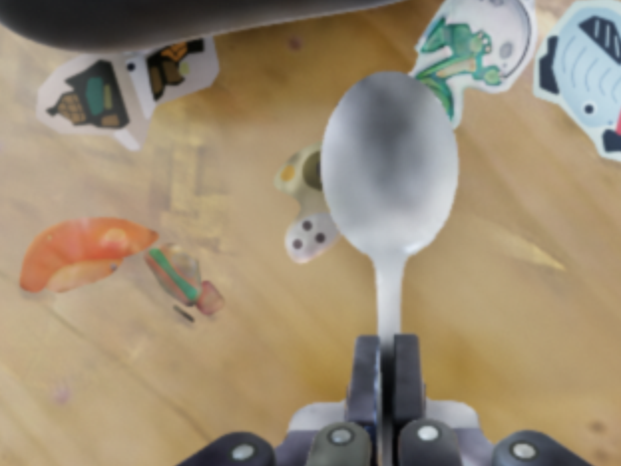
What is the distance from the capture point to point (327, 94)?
0.21 meters

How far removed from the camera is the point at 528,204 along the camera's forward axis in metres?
0.20

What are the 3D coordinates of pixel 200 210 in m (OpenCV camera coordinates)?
(-0.039, -0.008, 0.220)

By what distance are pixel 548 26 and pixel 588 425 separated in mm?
145

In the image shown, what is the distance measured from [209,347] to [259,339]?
18 millimetres

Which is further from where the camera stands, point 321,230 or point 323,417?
point 321,230

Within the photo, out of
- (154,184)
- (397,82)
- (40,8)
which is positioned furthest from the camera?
(154,184)

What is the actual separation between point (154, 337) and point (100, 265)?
0.107 feet

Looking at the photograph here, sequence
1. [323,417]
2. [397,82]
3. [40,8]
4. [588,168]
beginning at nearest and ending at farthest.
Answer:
1. [323,417]
2. [397,82]
3. [40,8]
4. [588,168]

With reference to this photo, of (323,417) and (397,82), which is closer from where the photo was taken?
(323,417)

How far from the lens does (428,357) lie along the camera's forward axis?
0.20 metres

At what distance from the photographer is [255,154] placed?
0.714 ft

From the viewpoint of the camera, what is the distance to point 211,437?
0.701 ft

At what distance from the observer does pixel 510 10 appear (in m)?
0.21

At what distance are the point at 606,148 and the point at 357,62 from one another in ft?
0.31

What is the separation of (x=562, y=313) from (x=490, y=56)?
9.7 cm

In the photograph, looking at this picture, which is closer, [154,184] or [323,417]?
[323,417]

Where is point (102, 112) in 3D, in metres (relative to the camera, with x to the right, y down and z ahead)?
(-0.074, -0.043, 0.227)

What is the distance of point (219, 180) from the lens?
21.9cm

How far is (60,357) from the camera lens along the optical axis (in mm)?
224

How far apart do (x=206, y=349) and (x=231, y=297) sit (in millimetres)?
21

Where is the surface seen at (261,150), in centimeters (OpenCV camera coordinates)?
(-1.7, -2.9, 21.7)

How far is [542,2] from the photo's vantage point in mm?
205
